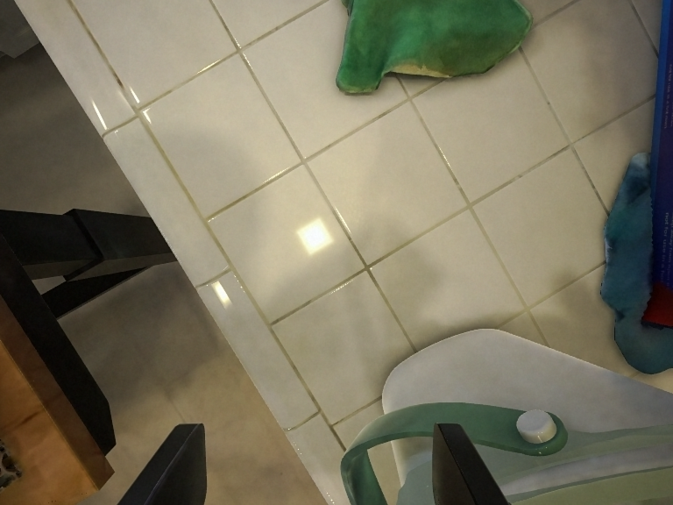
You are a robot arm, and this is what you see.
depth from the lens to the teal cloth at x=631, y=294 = 33.4 cm.
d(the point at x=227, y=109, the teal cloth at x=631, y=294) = 40.3 cm.
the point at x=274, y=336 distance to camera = 33.5 cm.
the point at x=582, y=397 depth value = 18.0 cm.
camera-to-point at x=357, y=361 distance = 33.9 cm.
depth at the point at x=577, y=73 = 33.7 cm.
